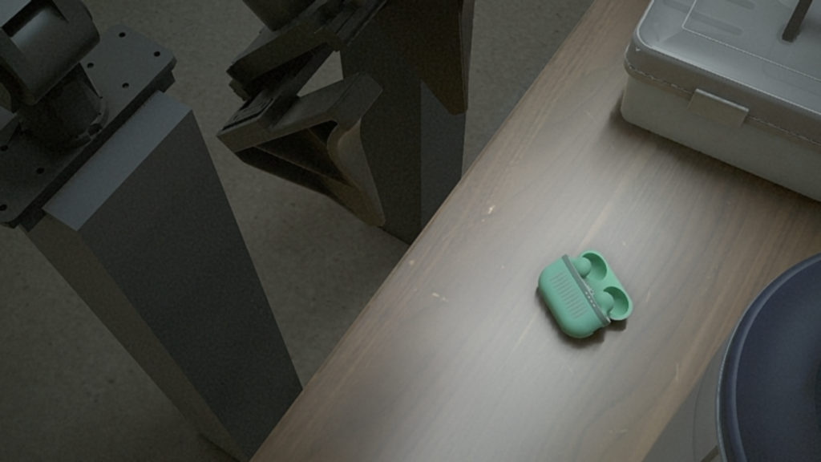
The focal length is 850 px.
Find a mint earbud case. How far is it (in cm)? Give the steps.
Location: (554, 277)
Opposite edges: (561, 256), (603, 326)
Size in pixels = √((603 - 561)² + (326 - 256)²) = 82 px
Real size ≈ 5.8 cm
Distance from the camera = focal length · real size / size in pixels = 850 · 5.8 / 82 = 60.1 cm
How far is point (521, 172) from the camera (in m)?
0.687
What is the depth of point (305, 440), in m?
0.586
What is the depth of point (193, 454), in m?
1.453
